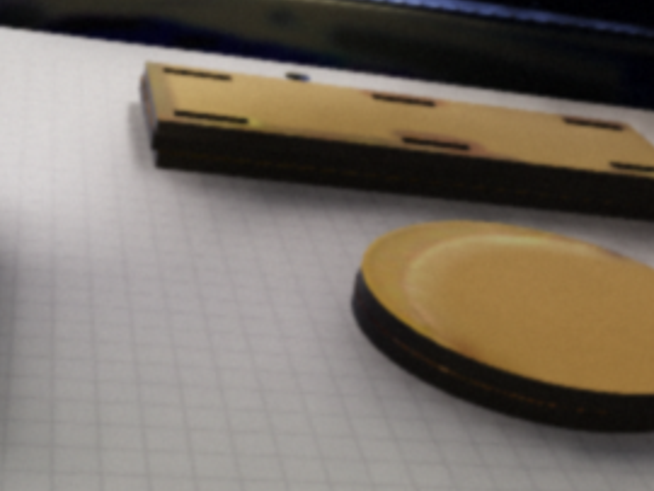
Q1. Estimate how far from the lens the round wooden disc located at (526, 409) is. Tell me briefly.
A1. About 7.1in from the camera.

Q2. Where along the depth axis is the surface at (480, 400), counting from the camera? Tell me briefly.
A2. 7.1in.

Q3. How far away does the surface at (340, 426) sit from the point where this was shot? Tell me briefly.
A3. Close to 6.8in.

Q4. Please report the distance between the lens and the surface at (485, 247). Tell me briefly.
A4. Maybe 8.6in.

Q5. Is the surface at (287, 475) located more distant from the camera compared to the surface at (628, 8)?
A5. no

